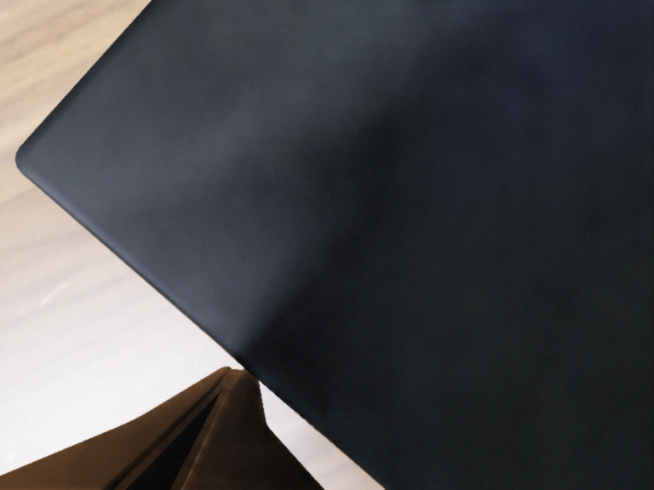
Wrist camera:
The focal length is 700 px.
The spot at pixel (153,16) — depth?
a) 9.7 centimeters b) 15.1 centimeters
a
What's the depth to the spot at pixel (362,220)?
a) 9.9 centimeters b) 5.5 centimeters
a
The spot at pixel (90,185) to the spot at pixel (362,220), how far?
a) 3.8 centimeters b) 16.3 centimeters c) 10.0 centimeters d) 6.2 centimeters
a
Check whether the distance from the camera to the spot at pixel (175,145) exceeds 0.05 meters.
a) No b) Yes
b
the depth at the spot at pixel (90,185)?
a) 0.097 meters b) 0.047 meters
a
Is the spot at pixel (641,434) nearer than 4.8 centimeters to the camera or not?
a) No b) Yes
a
